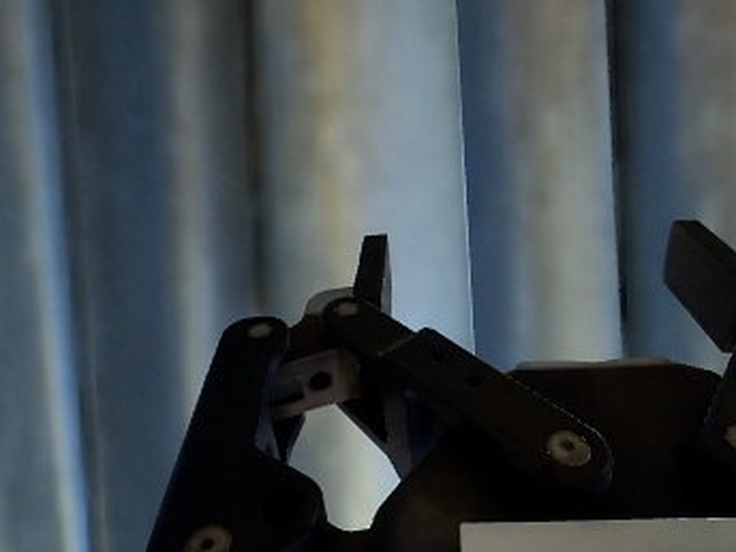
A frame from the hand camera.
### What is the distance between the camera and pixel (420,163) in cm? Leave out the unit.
22.8

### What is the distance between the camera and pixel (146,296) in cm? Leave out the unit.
30.5

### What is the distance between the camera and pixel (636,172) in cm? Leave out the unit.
31.2

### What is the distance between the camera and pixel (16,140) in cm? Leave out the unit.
23.1

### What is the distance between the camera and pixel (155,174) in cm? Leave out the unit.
28.8

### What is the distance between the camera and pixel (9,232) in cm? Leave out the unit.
24.1

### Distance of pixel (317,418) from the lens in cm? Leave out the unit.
23.9

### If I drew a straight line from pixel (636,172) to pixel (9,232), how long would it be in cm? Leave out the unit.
34.1

